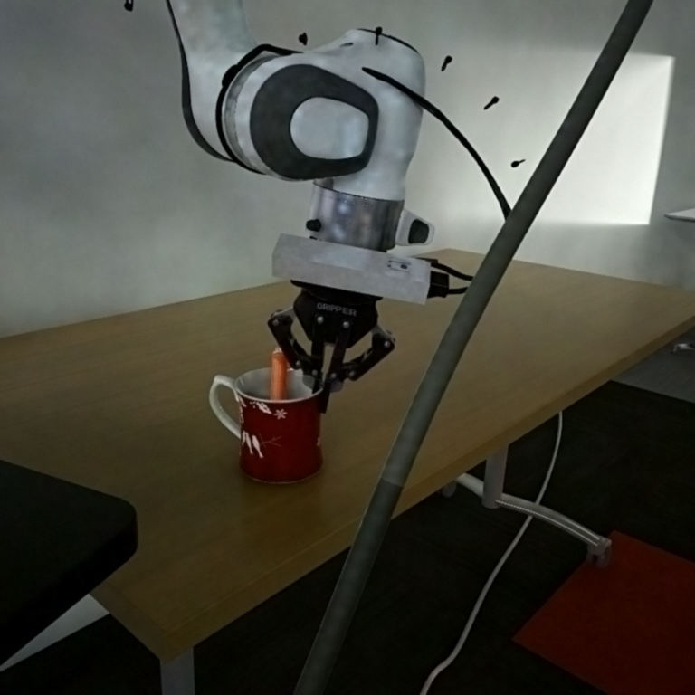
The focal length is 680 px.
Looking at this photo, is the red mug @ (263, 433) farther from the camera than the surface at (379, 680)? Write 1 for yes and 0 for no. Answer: 0
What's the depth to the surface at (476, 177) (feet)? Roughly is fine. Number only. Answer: 7
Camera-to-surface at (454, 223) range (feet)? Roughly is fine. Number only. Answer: 7
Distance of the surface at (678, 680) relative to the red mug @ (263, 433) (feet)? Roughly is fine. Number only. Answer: 4
